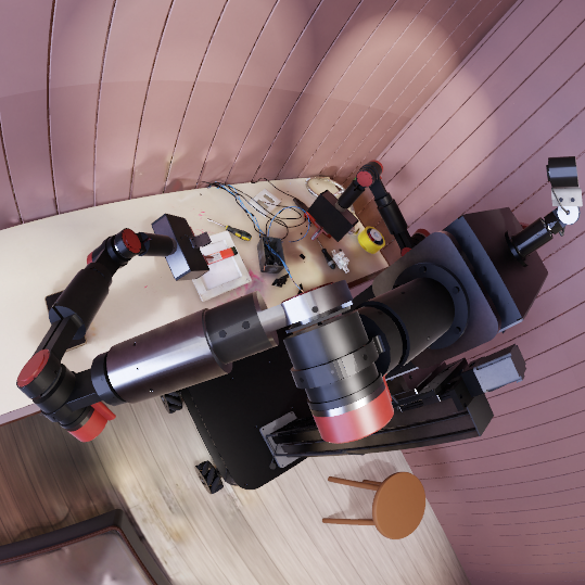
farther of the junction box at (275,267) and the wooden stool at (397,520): wooden stool
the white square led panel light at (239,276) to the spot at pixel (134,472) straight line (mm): 1028
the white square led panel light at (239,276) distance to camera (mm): 919
